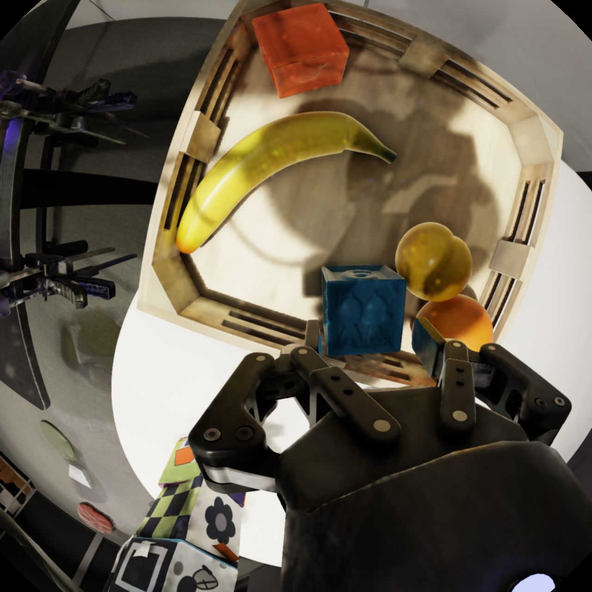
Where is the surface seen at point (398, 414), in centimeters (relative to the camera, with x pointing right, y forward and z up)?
(3.4, 7.8, -3.9)

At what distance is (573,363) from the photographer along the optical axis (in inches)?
9.82

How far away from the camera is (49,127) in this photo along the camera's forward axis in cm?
17.6

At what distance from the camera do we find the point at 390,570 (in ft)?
0.069

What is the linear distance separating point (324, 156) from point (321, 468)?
206 millimetres

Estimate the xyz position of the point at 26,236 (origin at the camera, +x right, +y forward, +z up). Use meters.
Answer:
(-1.546, 0.957, 0.343)

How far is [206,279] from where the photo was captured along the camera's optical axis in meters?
0.227

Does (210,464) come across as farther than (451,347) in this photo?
No

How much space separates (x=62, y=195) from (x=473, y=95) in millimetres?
563

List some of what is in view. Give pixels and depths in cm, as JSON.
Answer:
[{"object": "yellow toy banana", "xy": [245, 170], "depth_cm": 16.8}, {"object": "red toy cube", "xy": [299, 52], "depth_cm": 12.7}, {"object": "patterned cube", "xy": [189, 514], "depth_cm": 16.6}, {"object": "small yellow toy fruit", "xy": [423, 261], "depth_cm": 16.5}, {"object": "blue toy block", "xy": [354, 317], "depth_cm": 17.7}]

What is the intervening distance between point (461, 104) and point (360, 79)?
0.321 feet

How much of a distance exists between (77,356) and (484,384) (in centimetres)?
172.4

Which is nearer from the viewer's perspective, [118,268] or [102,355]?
[118,268]

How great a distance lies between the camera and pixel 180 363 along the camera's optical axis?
26.0cm

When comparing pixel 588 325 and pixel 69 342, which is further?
pixel 69 342

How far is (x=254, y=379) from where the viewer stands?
3.93 inches

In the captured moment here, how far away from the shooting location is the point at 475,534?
20mm

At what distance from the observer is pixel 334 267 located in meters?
0.216
